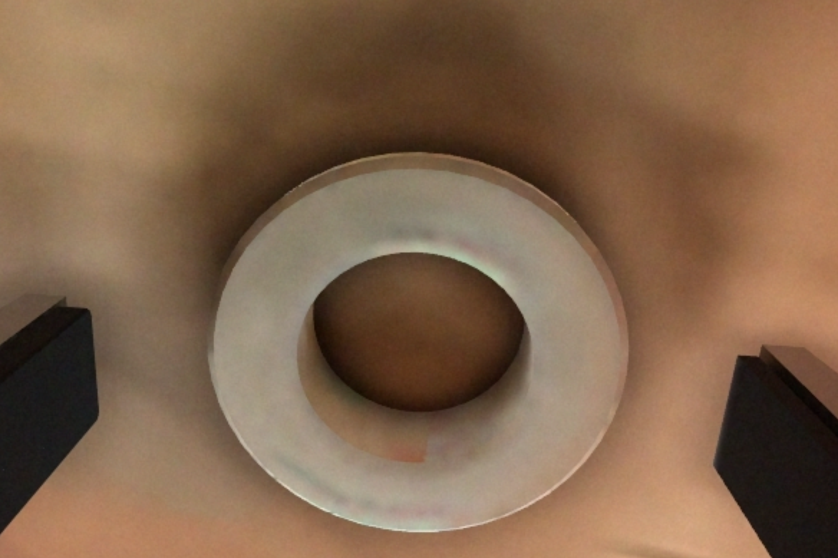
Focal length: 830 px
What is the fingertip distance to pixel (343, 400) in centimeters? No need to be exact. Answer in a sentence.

That's about 1 cm.

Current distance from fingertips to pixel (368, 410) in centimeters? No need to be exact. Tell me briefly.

Around 1 cm to pixel (368, 410).

